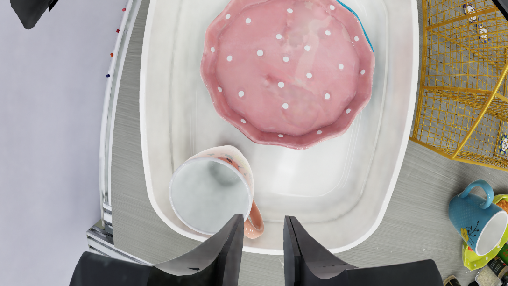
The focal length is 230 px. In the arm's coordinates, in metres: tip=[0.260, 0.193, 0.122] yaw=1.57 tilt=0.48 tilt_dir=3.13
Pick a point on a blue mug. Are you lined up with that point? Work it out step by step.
Blue mug: pixel (465, 206)
Where the gripper would land: (270, 150)
Gap right in the image ≈ 0.321 m
Gap up in the image ≈ -0.070 m
Image right, in the arm's axes = (cos(yaw), sin(yaw)) = (cos(1.57), sin(1.57)) = (0.001, 1.000)
Image up, in the arm's axes = (-sin(yaw), cos(yaw)) = (-1.000, 0.001)
Move = gap right × image right + gap up × image up = 0.321 × (0.001, 1.000) + (-0.070) × (-1.000, 0.001) = (0.070, 0.321) m
New position = tip + move = (0.260, 0.193) + (0.070, 0.321) = (0.330, 0.514) m
Distance to move = √(0.070² + 0.321²) = 0.329 m
Lined up (within 0.02 m)? 0.329 ≥ 0.02, so no
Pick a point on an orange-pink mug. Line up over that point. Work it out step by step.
Orange-pink mug: pixel (208, 192)
Where the gripper would land: (270, 150)
Gap right in the image ≈ -0.078 m
Gap up in the image ≈ -0.043 m
Image right, in the arm's axes = (cos(yaw), sin(yaw)) = (cos(1.57), sin(1.57)) = (0.001, 1.000)
Image up, in the arm's axes = (-sin(yaw), cos(yaw)) = (-1.000, 0.001)
Move = gap right × image right + gap up × image up = -0.078 × (0.001, 1.000) + (-0.043) × (-1.000, 0.001) = (0.043, -0.078) m
New position = tip + move = (0.260, 0.193) + (0.043, -0.078) = (0.303, 0.115) m
Distance to move = √(0.043² + (-0.078)²) = 0.089 m
Lined up to begin with (within 0.02 m)? 0.089 ≥ 0.02, so no
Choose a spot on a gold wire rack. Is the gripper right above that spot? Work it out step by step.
Gold wire rack: pixel (414, 135)
Where the gripper would land: (270, 150)
Gap right in the image ≈ 0.182 m
Gap up in the image ≈ 0.035 m
Image right, in the arm's axes = (cos(yaw), sin(yaw)) = (cos(1.57), sin(1.57)) = (0.001, 1.000)
Image up, in the arm's axes = (-sin(yaw), cos(yaw)) = (-1.000, 0.001)
Move = gap right × image right + gap up × image up = 0.182 × (0.001, 1.000) + 0.035 × (-1.000, 0.001) = (-0.035, 0.182) m
New position = tip + move = (0.260, 0.193) + (-0.035, 0.182) = (0.225, 0.375) m
Distance to move = √((-0.035)² + 0.182²) = 0.185 m
Lined up (within 0.02 m)? 0.185 ≥ 0.02, so no
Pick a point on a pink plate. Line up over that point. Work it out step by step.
Pink plate: pixel (275, 82)
Where the gripper would land: (270, 150)
Gap right in the image ≈ 0.006 m
Gap up in the image ≈ 0.088 m
Image right, in the arm's axes = (cos(yaw), sin(yaw)) = (cos(1.57), sin(1.57)) = (0.001, 1.000)
Image up, in the arm's axes = (-sin(yaw), cos(yaw)) = (-1.000, 0.001)
Move = gap right × image right + gap up × image up = 0.006 × (0.001, 1.000) + 0.088 × (-1.000, 0.001) = (-0.088, 0.006) m
New position = tip + move = (0.260, 0.193) + (-0.088, 0.006) = (0.172, 0.199) m
Distance to move = √((-0.088)² + 0.006²) = 0.088 m
Lined up to begin with (within 0.02 m)? 0.088 ≥ 0.02, so no
